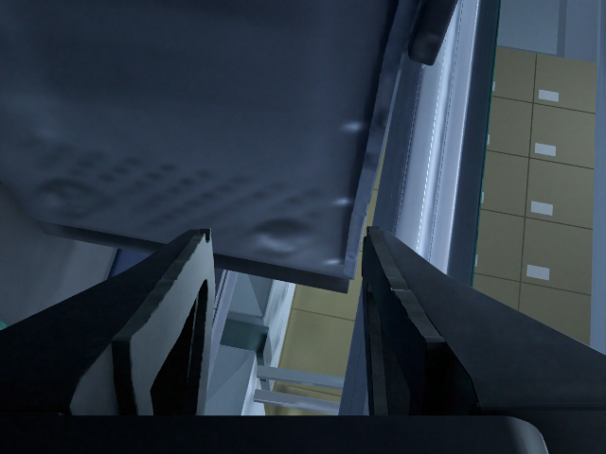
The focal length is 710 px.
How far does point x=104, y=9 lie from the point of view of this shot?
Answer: Approximately 7.8 inches.
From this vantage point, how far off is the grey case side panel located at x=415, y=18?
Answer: It's 6.7 inches away.
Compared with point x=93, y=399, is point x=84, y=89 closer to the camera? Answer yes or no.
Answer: no
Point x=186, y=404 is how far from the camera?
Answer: About 5.3 inches.
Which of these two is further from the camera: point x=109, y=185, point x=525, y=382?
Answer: Point x=109, y=185 is further away.
